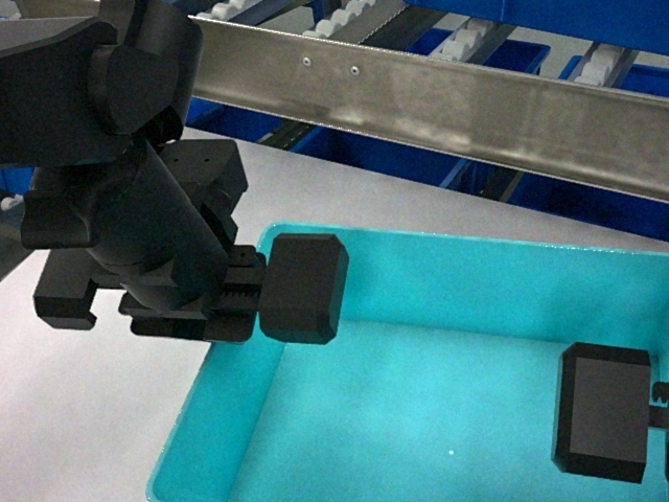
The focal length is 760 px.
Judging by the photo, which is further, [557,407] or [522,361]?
[522,361]

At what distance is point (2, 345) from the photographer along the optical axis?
730 mm

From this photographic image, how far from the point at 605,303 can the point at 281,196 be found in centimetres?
40.2

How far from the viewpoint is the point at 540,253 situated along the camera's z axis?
52.5cm

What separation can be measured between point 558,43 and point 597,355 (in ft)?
6.61

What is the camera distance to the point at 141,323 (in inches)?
18.39

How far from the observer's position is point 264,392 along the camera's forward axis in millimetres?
568

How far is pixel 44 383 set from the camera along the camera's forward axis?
2.268 feet

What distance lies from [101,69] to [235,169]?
17.2 cm

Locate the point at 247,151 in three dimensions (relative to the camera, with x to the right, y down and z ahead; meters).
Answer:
(-0.103, -0.118, 0.903)

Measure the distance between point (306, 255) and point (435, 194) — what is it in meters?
0.41

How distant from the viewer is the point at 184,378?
2.218ft

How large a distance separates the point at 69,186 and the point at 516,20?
0.56 m

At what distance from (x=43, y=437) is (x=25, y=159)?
447 millimetres

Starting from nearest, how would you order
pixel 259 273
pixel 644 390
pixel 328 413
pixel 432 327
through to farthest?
pixel 644 390
pixel 259 273
pixel 328 413
pixel 432 327

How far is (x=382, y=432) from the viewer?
53.6cm

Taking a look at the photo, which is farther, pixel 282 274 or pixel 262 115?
pixel 262 115

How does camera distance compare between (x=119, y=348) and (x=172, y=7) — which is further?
(x=119, y=348)

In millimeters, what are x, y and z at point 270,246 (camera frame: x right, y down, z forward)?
(-48, -4, 571)

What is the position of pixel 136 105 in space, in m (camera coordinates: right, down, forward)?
(-0.082, -0.060, 0.316)

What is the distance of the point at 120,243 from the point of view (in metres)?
0.36

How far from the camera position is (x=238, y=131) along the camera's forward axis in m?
1.73

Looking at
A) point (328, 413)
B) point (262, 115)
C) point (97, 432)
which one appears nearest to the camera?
point (328, 413)
